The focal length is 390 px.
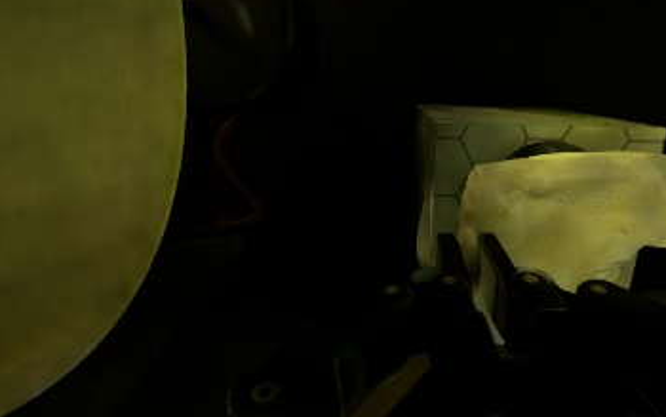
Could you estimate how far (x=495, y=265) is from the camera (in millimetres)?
128

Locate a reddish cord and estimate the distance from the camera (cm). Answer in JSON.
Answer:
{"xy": [250, 219], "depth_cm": 34.1}

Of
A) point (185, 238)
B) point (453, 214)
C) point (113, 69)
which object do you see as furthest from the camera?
point (185, 238)

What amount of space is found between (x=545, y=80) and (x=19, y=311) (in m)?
0.32

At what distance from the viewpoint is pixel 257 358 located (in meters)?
0.53

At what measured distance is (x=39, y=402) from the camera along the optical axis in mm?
550

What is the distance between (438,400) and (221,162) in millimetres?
283

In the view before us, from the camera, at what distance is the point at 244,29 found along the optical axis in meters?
0.27

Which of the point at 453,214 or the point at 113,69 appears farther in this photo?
the point at 453,214

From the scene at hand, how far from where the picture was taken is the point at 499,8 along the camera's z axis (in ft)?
0.87

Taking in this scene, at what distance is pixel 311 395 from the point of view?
0.08 metres

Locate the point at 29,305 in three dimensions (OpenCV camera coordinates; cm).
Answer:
(-4.5, 1.5, 6.9)

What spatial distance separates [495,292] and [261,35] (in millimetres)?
229

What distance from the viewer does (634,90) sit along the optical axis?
26.6cm

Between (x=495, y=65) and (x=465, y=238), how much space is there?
0.19 meters

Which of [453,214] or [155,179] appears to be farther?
[453,214]

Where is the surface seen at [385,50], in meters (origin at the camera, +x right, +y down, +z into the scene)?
(0.044, -0.119, 0.287)

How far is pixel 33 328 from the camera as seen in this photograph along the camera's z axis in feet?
0.24
